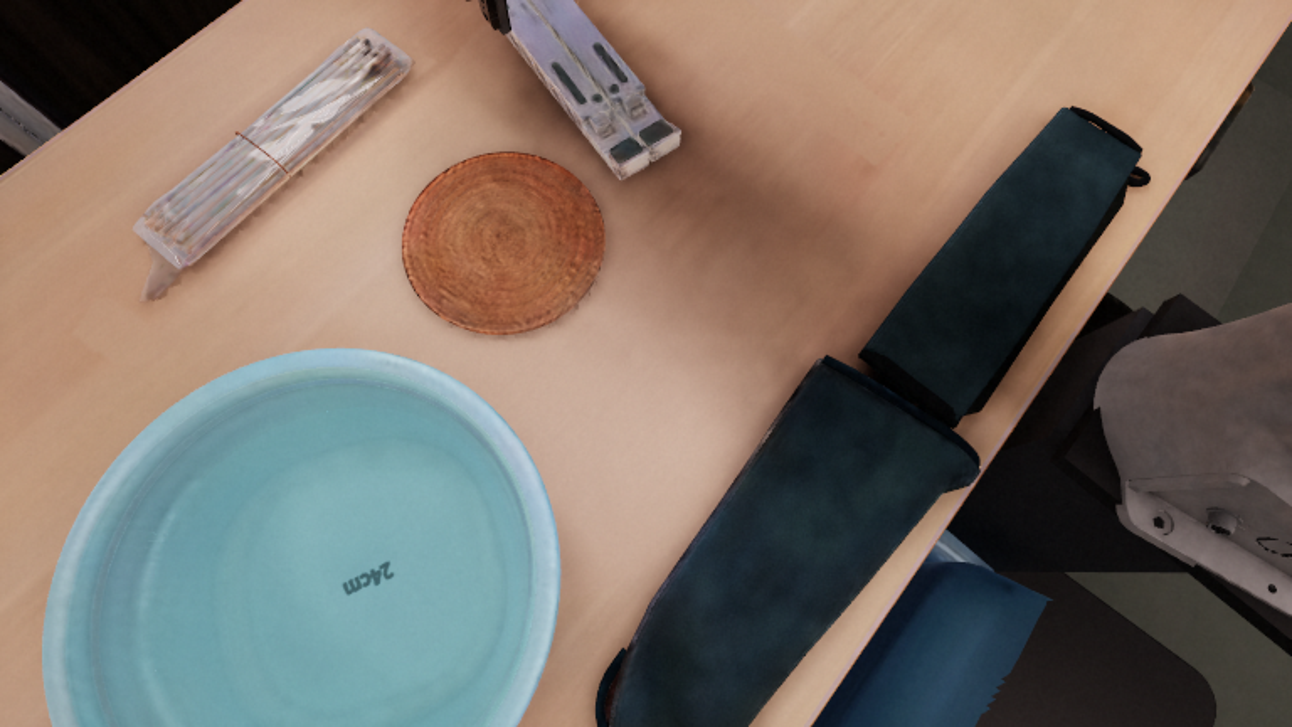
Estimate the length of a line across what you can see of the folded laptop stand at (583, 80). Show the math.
Actual span ~ 6.3 cm
Opposite edges: (558, 100), (617, 54)
Span in pixels = sqrt((617 - 558)**2 + (100 - 54)**2) = 75 px
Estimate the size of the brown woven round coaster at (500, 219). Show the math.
Actual span ~ 15.1 cm
Opposite edges: (402, 243), (605, 243)
Span in pixels = 605 - 402 = 203 px
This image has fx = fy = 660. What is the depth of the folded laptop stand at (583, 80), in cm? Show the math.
Distance = focal length * actual span / span in pixels = 660 * 6.3 / 75 = 55.4 cm
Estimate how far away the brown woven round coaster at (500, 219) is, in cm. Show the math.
Distance = focal length * actual span / span in pixels = 660 * 15.1 / 203 = 49.1 cm
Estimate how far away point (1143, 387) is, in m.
0.45
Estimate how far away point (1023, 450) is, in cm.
51.6
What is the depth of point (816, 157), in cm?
54.0
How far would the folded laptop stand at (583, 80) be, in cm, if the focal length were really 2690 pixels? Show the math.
Distance = focal length * actual span / span in pixels = 2690 * 6.3 / 75 = 226.0 cm
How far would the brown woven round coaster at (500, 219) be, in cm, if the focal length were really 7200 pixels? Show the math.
Distance = focal length * actual span / span in pixels = 7200 * 15.1 / 203 = 535.6 cm
